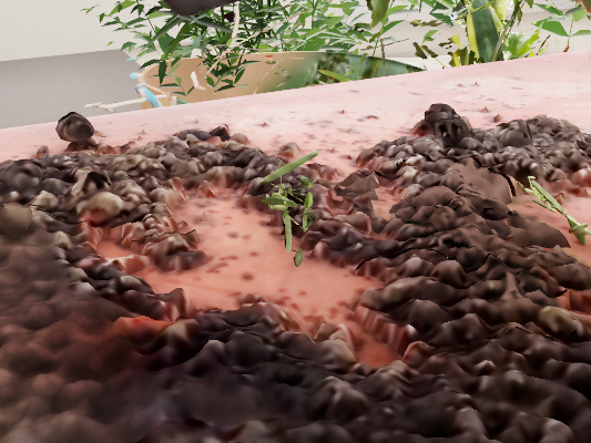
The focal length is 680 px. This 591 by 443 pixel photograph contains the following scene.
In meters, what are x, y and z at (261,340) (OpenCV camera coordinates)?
(-0.010, 0.034, 0.192)

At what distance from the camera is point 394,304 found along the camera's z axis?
214 mm

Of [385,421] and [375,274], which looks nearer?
[385,421]

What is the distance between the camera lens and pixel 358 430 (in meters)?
0.158

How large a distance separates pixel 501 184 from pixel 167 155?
153 millimetres

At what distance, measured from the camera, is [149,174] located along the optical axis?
1.021ft

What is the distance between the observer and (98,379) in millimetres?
181

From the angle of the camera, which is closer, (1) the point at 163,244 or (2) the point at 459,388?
(2) the point at 459,388

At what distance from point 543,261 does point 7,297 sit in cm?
17.6

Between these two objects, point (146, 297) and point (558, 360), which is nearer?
point (558, 360)

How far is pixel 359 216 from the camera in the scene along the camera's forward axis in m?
0.269

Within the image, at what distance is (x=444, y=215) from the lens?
10.19 inches

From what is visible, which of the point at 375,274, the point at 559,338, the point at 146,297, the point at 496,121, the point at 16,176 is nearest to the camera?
the point at 559,338

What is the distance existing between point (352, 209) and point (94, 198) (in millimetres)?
105

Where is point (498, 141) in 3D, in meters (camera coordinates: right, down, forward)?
(0.099, -0.039, 0.329)

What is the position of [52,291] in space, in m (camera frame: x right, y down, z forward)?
(-0.077, 0.022, 0.218)

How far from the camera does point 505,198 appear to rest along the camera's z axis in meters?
0.288

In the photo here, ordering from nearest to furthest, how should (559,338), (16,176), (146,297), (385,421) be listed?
(385,421), (559,338), (146,297), (16,176)

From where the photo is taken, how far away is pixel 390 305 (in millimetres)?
213

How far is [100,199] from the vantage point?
27.7cm

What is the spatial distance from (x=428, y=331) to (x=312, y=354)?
0.037 m

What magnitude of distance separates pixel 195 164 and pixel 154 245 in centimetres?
7.5

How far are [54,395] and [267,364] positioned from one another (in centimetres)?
5.4
